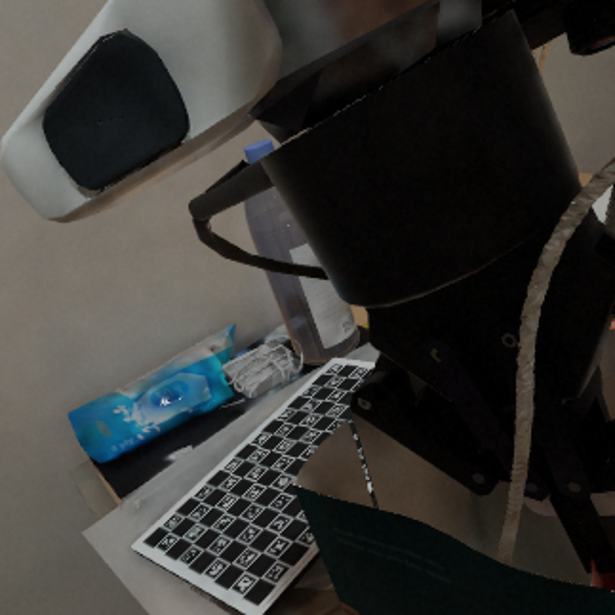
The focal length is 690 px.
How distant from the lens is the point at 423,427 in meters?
0.233

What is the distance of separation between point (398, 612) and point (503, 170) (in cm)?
15.0

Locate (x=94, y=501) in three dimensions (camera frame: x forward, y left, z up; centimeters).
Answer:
(85.6, 25.5, -23.9)

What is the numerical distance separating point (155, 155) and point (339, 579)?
0.161m

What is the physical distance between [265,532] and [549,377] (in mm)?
441

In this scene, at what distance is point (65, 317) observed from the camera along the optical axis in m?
0.858

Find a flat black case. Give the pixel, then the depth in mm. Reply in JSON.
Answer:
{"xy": [122, 469], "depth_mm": 756}

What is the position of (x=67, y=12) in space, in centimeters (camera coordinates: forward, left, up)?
(80.0, 23.7, 29.3)

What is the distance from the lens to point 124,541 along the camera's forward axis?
2.164 ft

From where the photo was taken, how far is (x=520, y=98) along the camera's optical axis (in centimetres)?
16.5

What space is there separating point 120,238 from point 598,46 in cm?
71.6

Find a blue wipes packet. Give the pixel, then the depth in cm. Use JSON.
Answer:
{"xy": [138, 419], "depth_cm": 78.4}

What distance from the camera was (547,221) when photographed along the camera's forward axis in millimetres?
169

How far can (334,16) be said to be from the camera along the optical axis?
0.485ft

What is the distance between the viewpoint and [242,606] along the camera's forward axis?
20.21 inches

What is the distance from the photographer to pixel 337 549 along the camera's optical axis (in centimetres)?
23.1
